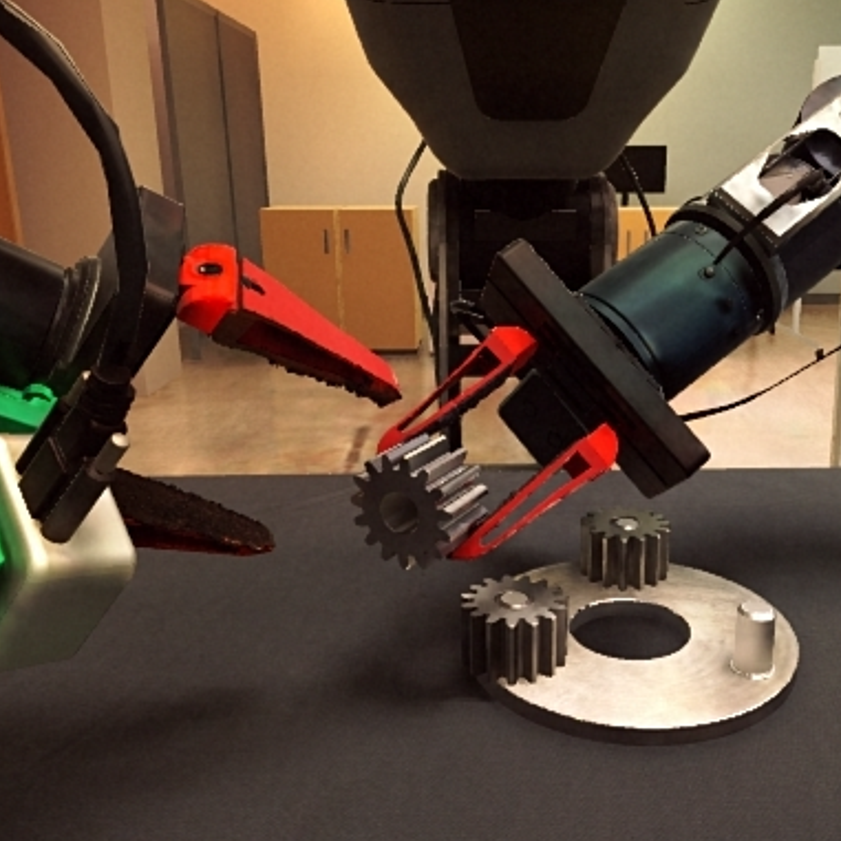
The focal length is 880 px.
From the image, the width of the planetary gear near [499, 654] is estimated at 1.6 inches.
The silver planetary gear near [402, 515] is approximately 1.7 inches in width.
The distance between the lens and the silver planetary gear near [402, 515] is 12.4 inches.
